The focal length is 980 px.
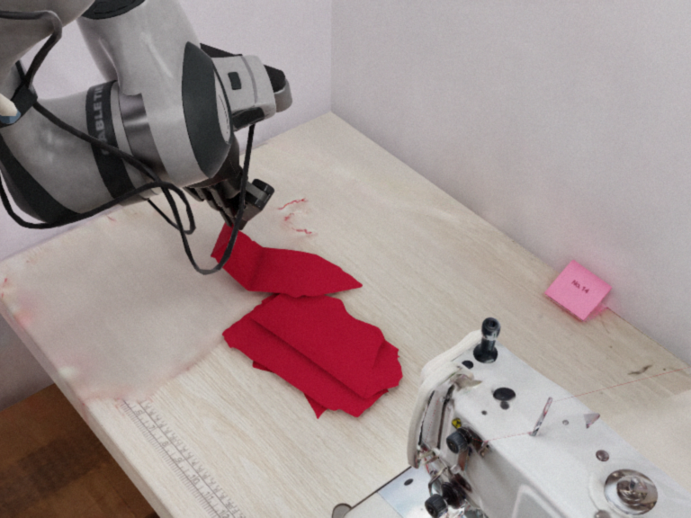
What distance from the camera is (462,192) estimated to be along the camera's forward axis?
49.78 inches

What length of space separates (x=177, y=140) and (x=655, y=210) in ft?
1.746

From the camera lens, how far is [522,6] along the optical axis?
1.043 metres

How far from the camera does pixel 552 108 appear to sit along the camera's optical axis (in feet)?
3.518

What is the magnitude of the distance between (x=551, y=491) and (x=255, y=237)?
616mm

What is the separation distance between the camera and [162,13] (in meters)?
0.759

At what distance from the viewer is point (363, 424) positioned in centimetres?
100.9

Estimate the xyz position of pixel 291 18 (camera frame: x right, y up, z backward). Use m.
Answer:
(-0.071, 0.315, -1.278)

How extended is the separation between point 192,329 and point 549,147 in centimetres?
45.3

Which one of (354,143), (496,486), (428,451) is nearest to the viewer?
(496,486)

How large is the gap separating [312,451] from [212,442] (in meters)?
0.102

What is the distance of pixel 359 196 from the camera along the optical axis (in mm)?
1283

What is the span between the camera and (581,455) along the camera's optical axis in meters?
0.716

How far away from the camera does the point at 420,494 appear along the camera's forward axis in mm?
948

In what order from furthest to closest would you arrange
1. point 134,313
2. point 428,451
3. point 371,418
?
point 134,313, point 371,418, point 428,451

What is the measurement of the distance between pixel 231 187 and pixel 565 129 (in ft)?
1.233

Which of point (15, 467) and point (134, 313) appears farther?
point (15, 467)

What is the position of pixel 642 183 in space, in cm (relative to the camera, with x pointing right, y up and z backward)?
(31.0, 7.9, -101.7)

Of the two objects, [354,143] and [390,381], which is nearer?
[390,381]

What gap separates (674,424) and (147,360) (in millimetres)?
565

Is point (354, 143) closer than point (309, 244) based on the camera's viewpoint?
No

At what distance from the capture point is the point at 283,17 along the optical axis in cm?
126.9

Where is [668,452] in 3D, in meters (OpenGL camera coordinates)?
(0.327, -0.196, -0.990)
